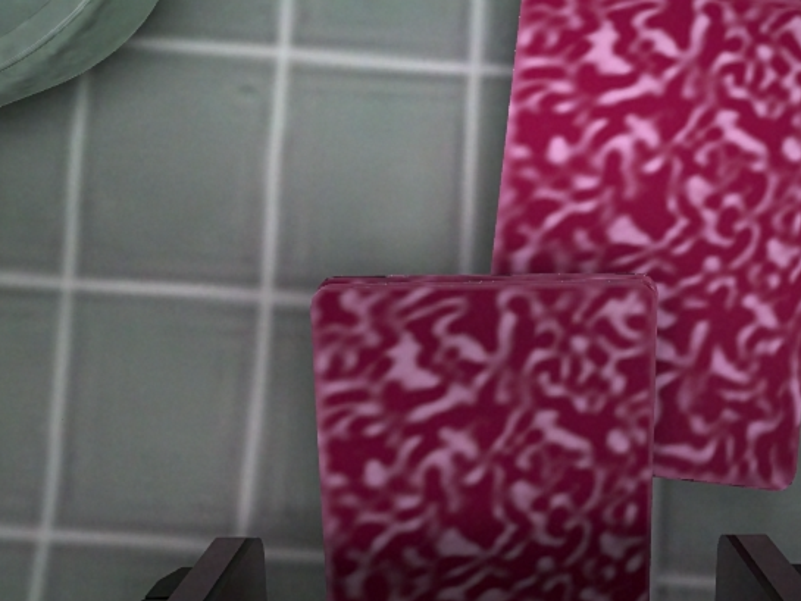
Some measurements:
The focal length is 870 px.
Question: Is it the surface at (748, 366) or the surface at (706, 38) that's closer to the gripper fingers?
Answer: surface at (748, 366)

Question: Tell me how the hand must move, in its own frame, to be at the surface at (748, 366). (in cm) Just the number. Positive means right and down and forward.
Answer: (4.5, -3.5, 1.2)

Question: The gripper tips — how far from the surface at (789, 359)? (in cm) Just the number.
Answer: 6.5

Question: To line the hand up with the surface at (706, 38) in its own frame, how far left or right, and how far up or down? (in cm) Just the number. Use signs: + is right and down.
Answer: (3.9, -9.2)

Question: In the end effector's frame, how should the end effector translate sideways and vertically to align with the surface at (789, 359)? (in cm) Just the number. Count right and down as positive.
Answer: (5.3, -3.7)

